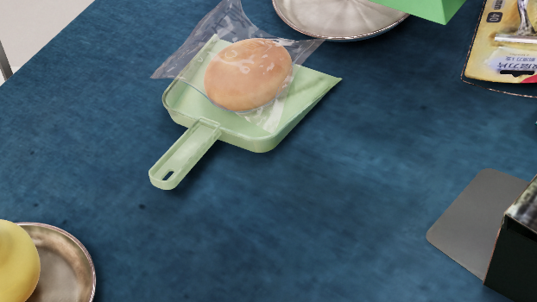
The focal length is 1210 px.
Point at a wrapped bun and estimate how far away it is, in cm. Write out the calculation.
Location: (255, 71)
Endpoints: (190, 33), (290, 86)
Size in pixels = √((290 − 190)² + (86 − 33)²) = 113 px
True size ≈ 10.0 cm
Depth = focal length × true size ÷ size in pixels = 1210 × 10.0 ÷ 113 = 107.1 cm
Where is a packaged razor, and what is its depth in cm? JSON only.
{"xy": [505, 54], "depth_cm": 101.6}
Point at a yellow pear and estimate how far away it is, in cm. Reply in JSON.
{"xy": [3, 267], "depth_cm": 88.1}
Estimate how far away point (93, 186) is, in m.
0.998
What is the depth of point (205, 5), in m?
1.131
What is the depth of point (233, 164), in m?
0.992
